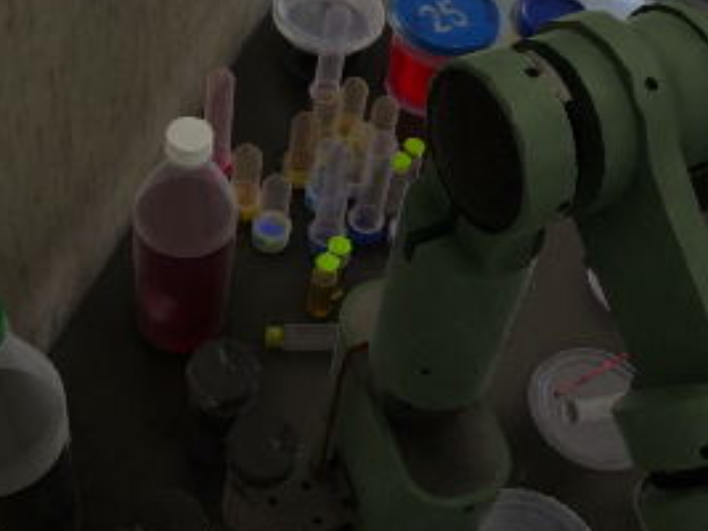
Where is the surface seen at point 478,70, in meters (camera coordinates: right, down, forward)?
(0.035, -0.055, 0.324)

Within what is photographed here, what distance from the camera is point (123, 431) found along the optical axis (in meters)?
0.82

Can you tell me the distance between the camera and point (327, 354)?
882 mm

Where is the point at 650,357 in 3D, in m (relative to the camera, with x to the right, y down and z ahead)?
(0.091, 0.027, 0.362)

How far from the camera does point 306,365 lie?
2.868ft

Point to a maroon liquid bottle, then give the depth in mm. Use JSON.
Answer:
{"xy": [202, 234], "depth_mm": 750}

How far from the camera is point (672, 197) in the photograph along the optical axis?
1.095ft

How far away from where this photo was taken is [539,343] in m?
0.91

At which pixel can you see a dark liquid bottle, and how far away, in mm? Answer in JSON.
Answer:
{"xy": [17, 465], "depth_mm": 607}

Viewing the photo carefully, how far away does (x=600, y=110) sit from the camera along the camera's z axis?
32.6cm

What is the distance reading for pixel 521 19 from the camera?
3.238 ft

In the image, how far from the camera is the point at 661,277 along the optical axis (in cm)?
34.3

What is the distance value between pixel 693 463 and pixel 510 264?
0.08 meters

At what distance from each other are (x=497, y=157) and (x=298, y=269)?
60.7 cm
